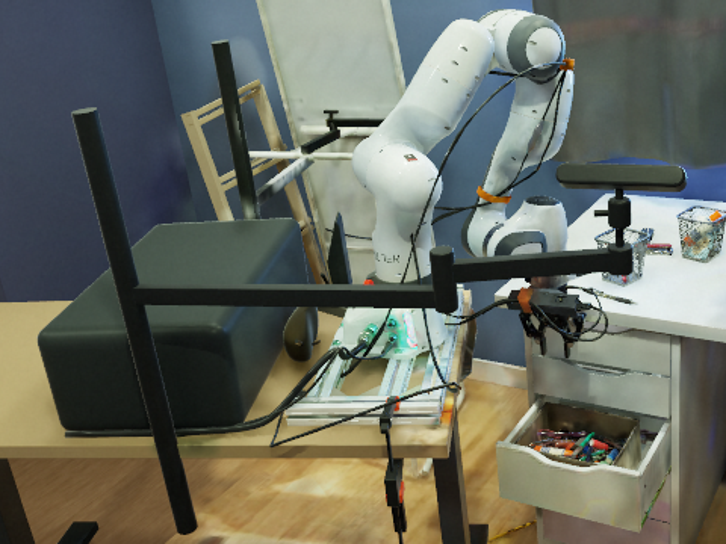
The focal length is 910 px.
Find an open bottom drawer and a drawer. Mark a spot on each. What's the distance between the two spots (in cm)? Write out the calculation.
Open bottom drawer: pixel (619, 491), depth ≈ 188.7 cm
Drawer: pixel (631, 387), depth ≈ 203.8 cm
Gap across the image ≈ 20.8 cm
Depth gap = 203.8 - 188.7 = 15.1 cm
Straight-line distance = √(gap across the image² + depth gap²) = √(20.8² + 15.1²) = 25.7 cm
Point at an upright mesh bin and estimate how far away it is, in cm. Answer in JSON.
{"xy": [716, 231], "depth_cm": 212.2}
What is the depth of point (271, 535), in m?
2.543
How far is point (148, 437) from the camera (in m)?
1.605
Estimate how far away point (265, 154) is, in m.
2.559
